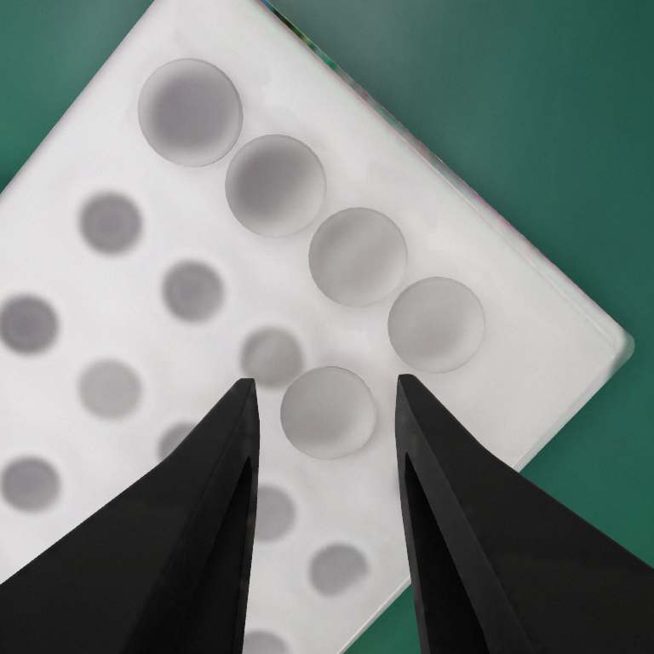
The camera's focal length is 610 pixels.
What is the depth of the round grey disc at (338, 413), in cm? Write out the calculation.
Real size ≈ 2.0 cm
Opposite edges: (280, 413), (376, 413)
Apparent size = 376 - 280 = 96 px
Depth = focal length * real size / apparent size = 610 * 2.0 / 96 = 12.7 cm
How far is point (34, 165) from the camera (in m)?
0.12
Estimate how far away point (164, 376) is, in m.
0.13
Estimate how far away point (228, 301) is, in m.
0.12
